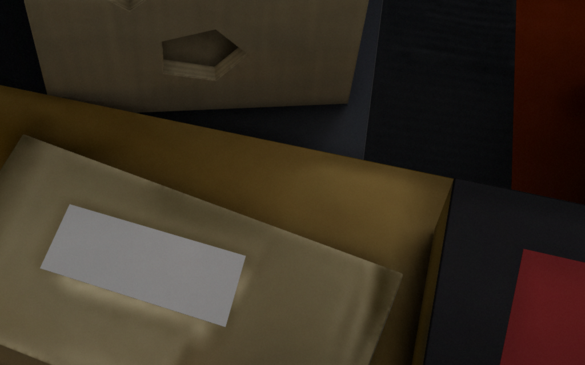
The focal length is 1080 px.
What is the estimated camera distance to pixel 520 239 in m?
0.412

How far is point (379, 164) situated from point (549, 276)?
103 millimetres

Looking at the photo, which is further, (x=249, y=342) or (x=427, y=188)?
(x=427, y=188)

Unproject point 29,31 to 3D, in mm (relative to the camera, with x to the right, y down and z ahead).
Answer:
(-128, -74, 525)

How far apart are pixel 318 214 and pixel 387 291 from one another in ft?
0.227

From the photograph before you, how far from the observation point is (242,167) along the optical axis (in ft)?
1.549

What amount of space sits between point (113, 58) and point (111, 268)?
0.351 ft

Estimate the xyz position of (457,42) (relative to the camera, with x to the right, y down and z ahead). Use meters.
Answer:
(0.223, -0.190, 1.456)

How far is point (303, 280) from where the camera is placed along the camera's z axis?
0.405 metres

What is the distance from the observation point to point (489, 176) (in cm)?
135.5

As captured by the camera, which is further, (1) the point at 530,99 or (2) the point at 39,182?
(1) the point at 530,99

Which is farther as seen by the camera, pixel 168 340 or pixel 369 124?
pixel 369 124

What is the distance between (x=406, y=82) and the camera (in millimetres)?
1418

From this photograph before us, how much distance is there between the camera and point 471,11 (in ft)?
4.865

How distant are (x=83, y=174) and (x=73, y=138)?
5.7 centimetres

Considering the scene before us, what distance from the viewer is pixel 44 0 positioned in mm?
426

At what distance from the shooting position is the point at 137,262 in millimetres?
404

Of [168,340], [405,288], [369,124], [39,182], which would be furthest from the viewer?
[369,124]

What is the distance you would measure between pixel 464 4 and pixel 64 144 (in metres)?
1.095

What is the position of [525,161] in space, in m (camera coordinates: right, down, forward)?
(0.296, -0.027, 1.369)

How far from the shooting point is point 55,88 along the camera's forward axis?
1.578ft

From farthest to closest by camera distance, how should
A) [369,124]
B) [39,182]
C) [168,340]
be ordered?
[369,124] → [39,182] → [168,340]

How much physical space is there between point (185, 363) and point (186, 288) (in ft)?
0.096
